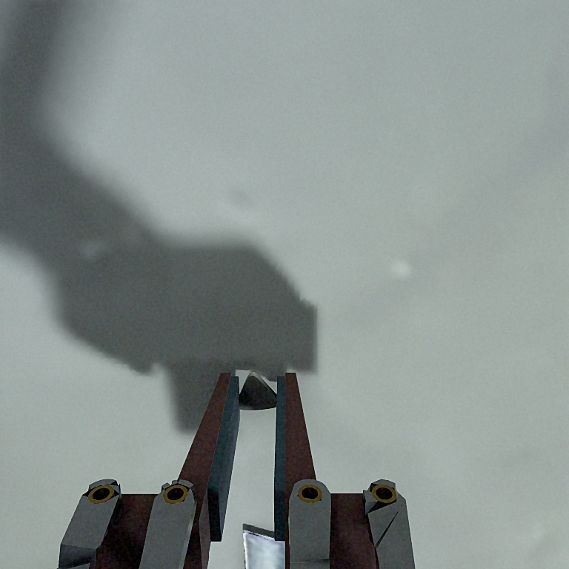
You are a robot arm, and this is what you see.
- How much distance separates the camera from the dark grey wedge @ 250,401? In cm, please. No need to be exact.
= 18
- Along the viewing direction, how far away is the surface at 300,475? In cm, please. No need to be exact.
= 13
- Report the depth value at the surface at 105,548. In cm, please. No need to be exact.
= 11
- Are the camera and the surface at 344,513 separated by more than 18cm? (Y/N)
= N
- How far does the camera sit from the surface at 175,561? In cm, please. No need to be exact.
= 10
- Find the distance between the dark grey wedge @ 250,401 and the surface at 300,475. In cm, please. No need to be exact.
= 6
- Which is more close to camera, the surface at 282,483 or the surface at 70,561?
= surface at 70,561
